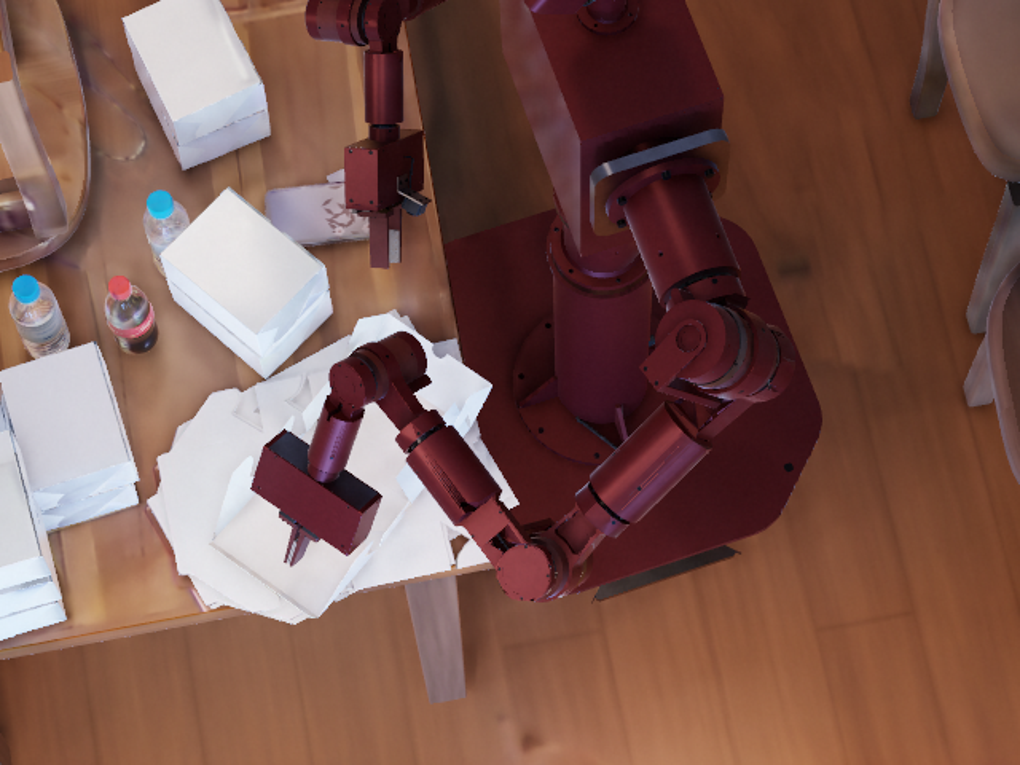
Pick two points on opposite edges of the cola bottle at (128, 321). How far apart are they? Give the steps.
Actual size ~ 5.5 cm
Opposite edges: (110, 327), (154, 314)
Apparent size = sqrt((154 - 110)**2 + (327 - 314)**2) = 46 px
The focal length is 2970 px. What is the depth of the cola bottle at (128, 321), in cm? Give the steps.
Distance = focal length * actual size / apparent size = 2970 * 5.5 / 46 = 355.1 cm
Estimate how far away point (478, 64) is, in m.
4.676
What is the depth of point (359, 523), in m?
3.364
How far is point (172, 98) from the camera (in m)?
3.659
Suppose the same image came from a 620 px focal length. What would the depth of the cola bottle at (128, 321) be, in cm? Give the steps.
Distance = focal length * actual size / apparent size = 620 * 5.5 / 46 = 74.1 cm
